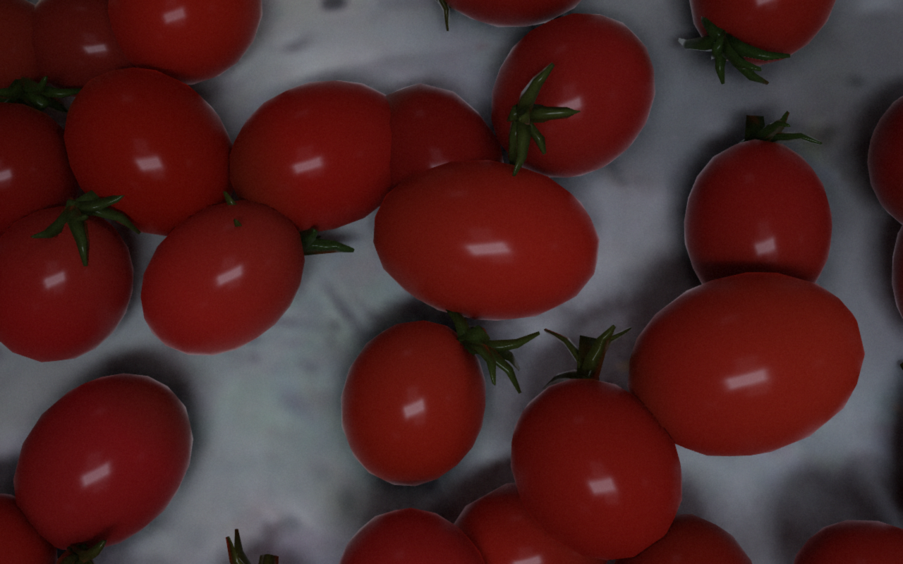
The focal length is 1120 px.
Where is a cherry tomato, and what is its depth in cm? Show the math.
Pixel: (91, 484)
Opposite edges: (26, 518), (182, 403)
Span in pixels = sqrt((182 - 26)^2 + (518 - 403)^2) = 194 px
Real span ≈ 2.9 cm
Distance from the camera = focal length * real span / span in pixels = 1120 * 2.9 / 194 = 16.7 cm
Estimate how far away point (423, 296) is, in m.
0.184
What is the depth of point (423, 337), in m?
0.178
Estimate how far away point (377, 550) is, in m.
0.163
